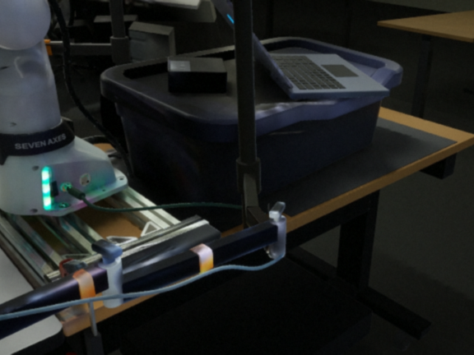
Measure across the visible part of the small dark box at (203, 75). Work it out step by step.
Physical size ≈ 11.6 cm
Opposite edges: (167, 75), (226, 75)
Apparent size = 226 - 167 = 59 px
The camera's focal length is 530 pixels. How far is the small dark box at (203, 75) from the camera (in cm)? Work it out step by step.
Depth = focal length · physical size / apparent size = 530 · 11.6 / 59 = 104.2 cm
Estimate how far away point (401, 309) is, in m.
1.75
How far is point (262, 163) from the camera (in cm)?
104.8
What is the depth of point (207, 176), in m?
0.98
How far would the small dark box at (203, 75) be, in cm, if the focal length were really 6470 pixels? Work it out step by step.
Depth = focal length · physical size / apparent size = 6470 · 11.6 / 59 = 1272.1 cm
